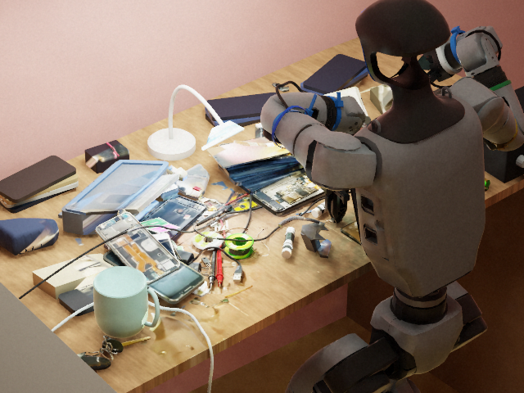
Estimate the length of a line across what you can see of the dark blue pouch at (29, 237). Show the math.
True span ≈ 5.9 cm
Endpoints: (29, 217), (29, 251)
Span in pixels = 251 - 217 = 34 px
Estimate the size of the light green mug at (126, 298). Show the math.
True span ≈ 11.5 cm
Endpoints: (126, 266), (126, 338)
Span in pixels = 338 - 266 = 72 px
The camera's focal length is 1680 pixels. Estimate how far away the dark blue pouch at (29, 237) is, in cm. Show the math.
Distance from the camera = focal length * true span / span in pixels = 1680 * 5.9 / 34 = 291.5 cm
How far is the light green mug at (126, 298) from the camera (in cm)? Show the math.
Distance from the camera = focal length * true span / span in pixels = 1680 * 11.5 / 72 = 268.3 cm
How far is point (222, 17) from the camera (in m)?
3.247
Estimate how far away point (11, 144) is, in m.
3.063
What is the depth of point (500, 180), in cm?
306.2
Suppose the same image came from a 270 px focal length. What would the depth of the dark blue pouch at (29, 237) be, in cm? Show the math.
Distance from the camera = focal length * true span / span in pixels = 270 * 5.9 / 34 = 46.9 cm
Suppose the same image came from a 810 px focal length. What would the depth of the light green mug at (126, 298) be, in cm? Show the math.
Distance from the camera = focal length * true span / span in pixels = 810 * 11.5 / 72 = 129.4 cm
